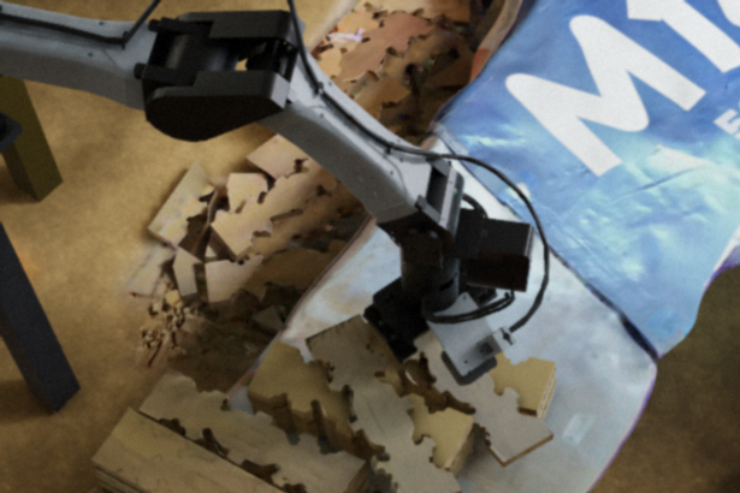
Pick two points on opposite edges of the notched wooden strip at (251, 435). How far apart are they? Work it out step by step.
Actual span ≈ 23.5 cm
Endpoints: (157, 383), (349, 491)
Span in the image = √((349 - 157)² + (491 - 383)²) = 220 px
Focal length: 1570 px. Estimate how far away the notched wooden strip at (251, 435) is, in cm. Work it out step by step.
Distance = focal length × actual span / span in the image = 1570 × 23.5 / 220 = 167.7 cm
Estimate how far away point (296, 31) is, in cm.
129.5
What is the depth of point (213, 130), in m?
1.314
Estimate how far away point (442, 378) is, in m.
1.644
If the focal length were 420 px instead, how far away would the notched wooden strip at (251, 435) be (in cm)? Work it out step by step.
Distance = focal length × actual span / span in the image = 420 × 23.5 / 220 = 44.9 cm
